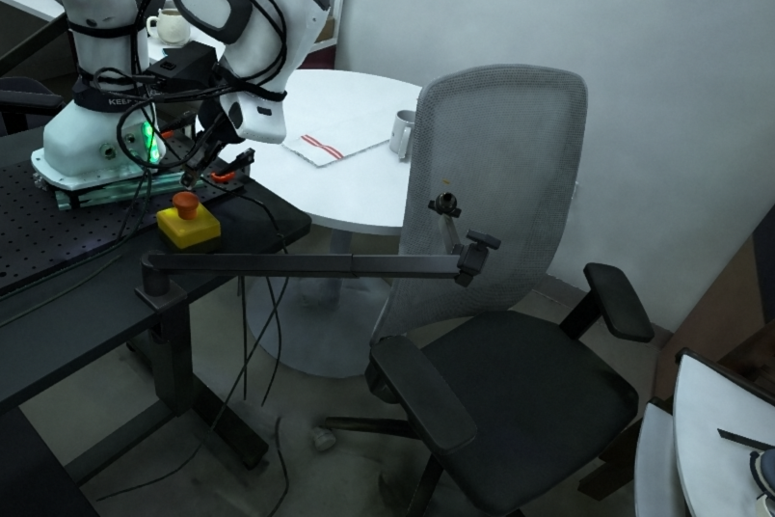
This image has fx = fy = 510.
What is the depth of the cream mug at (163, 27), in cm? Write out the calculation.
Real size ≈ 14.3 cm
Endpoints: (146, 27), (189, 27)
Apparent size = 189 − 146 = 43 px
Distance = focal length × real size / apparent size = 510 × 14.3 / 43 = 169.6 cm
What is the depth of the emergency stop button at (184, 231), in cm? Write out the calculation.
Real size ≈ 8.8 cm
Endpoints: (167, 246), (209, 211)
Apparent size = √((209 − 167)² + (246 − 211)²) = 55 px
Distance = focal length × real size / apparent size = 510 × 8.8 / 55 = 81.6 cm
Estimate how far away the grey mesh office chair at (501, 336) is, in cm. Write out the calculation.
Real size ≈ 85.5 cm
Endpoints: (454, 482), (584, 80)
Apparent size = √((584 − 454)² + (482 − 80)²) = 422 px
Distance = focal length × real size / apparent size = 510 × 85.5 / 422 = 103.3 cm
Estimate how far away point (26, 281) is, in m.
0.73
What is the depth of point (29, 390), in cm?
61.6
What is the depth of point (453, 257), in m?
0.53
